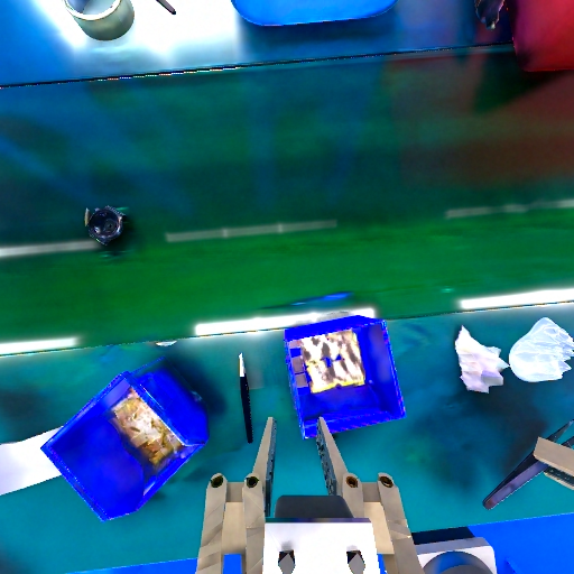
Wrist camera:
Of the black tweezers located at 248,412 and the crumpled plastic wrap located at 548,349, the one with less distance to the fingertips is the black tweezers.
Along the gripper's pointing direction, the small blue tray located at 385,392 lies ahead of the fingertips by two inches.
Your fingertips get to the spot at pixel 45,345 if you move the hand thirteen inches left, two inches up and three inches forward.
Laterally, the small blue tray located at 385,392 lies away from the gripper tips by four inches right.
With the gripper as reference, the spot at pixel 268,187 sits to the left.
